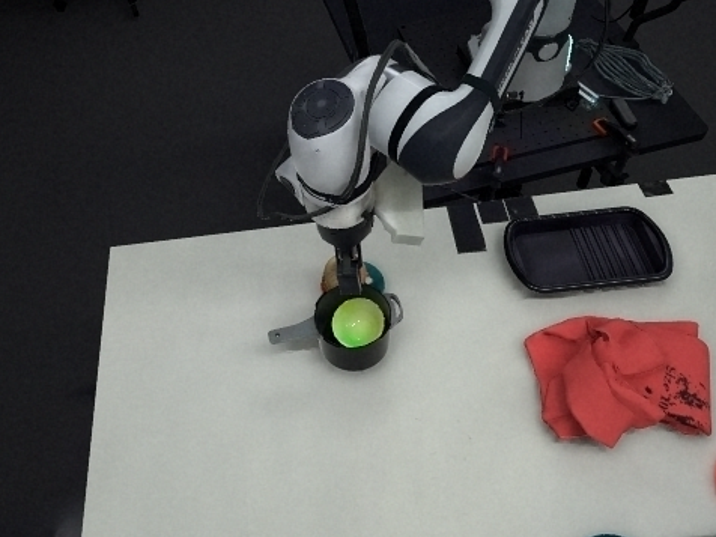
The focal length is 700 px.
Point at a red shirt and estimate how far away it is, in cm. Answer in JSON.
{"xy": [632, 385], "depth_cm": 98.1}
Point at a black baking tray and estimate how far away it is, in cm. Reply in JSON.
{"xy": [632, 250], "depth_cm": 116.4}
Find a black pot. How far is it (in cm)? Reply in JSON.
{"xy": [333, 352], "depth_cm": 104.2}
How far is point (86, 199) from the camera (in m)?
2.45
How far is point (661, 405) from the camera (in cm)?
96.5
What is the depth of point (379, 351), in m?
1.05
